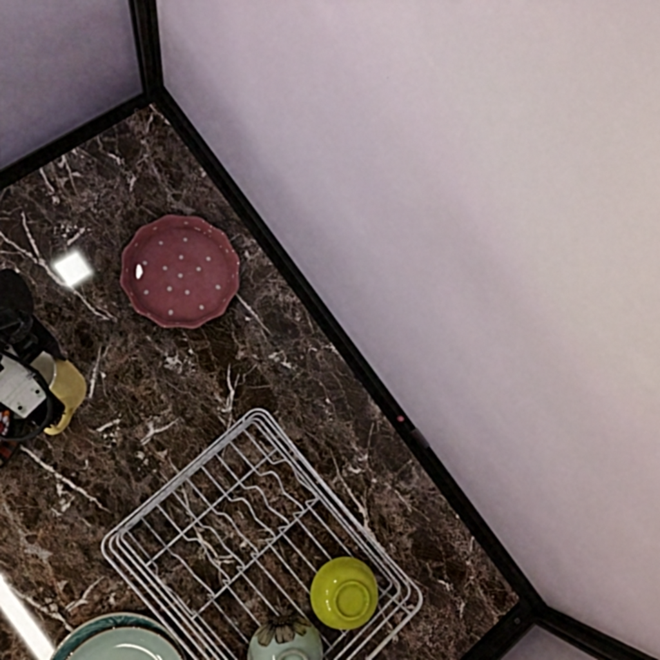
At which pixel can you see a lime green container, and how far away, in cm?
[347, 598], 102.2 cm

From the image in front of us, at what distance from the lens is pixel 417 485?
114.8 centimetres

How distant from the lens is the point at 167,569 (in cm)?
104.2

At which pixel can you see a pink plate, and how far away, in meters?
(162,269), 1.104 meters

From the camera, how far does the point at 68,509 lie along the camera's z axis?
1026 millimetres

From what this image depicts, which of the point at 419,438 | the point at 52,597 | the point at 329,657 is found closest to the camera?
the point at 52,597

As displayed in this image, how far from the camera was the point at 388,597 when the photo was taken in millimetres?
1108

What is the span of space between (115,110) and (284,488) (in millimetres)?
743

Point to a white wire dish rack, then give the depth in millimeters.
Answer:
(410,615), 996 millimeters

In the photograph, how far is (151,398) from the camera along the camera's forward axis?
107.8 cm

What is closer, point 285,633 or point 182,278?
point 285,633

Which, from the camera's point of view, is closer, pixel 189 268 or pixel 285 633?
pixel 285 633

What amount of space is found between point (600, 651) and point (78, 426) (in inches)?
34.94

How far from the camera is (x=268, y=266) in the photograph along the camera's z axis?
45.40 inches

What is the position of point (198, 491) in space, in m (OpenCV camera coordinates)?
(-0.212, 0.260, 1.045)

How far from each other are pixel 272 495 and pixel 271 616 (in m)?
0.192

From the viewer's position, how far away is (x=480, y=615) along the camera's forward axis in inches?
44.70

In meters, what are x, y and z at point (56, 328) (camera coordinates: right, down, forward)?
(-0.449, -0.003, 1.065)

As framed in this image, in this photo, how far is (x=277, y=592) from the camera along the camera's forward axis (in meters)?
1.072

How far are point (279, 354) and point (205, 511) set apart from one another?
0.288m
